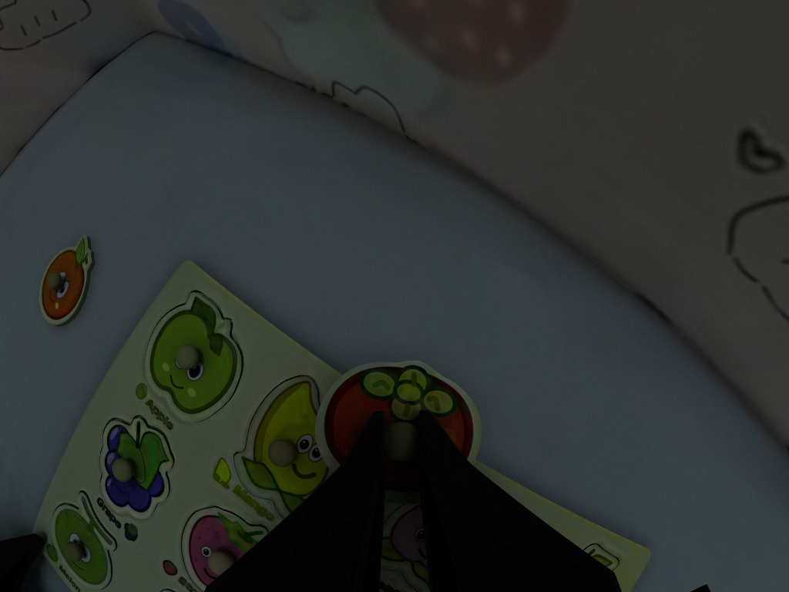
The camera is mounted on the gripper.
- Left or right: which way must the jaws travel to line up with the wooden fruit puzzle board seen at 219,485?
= left
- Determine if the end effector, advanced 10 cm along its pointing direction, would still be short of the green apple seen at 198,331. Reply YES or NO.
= NO.
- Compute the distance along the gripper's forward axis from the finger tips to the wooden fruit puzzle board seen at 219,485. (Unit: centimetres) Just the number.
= 1.1
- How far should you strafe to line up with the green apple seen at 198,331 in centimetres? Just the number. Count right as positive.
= -9.8
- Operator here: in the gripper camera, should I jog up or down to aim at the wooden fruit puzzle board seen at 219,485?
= down
